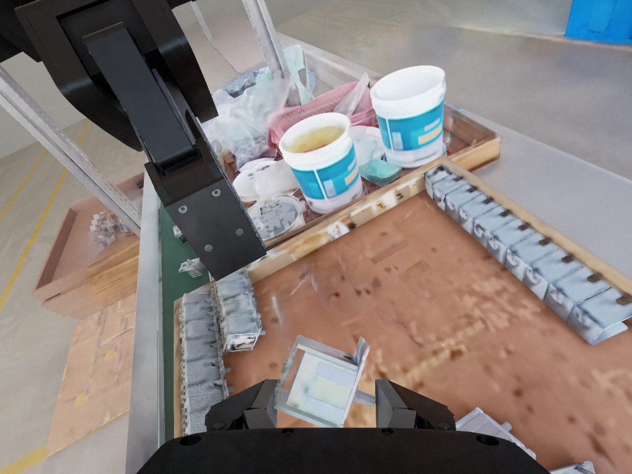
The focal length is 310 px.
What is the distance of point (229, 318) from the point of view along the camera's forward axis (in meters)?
0.339

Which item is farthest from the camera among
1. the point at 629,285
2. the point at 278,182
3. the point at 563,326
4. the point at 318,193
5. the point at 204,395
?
the point at 278,182

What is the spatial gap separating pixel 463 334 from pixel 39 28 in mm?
337

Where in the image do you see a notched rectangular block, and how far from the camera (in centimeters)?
(551, 263), 26.8 centimeters

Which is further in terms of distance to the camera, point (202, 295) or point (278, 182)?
point (278, 182)

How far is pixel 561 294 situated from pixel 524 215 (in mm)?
90

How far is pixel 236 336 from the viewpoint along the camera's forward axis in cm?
33.0

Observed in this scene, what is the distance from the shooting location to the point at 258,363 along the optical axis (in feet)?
1.117

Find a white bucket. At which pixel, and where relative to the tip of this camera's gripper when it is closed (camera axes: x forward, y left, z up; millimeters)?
(322, 182), offset (355, -5, 174)

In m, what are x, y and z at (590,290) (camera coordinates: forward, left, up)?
(0.244, -0.214, -0.042)

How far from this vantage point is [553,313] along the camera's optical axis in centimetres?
27.1

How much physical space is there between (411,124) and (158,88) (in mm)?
471

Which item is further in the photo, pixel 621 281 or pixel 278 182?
pixel 278 182

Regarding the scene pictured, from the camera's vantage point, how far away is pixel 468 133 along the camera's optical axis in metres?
0.595

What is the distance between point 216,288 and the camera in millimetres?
385

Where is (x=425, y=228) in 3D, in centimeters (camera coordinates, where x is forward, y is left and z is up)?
(37.8, -13.2, 1.1)

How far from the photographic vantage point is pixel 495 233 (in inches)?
12.01

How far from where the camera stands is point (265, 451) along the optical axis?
0.220 feet

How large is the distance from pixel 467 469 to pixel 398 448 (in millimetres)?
14
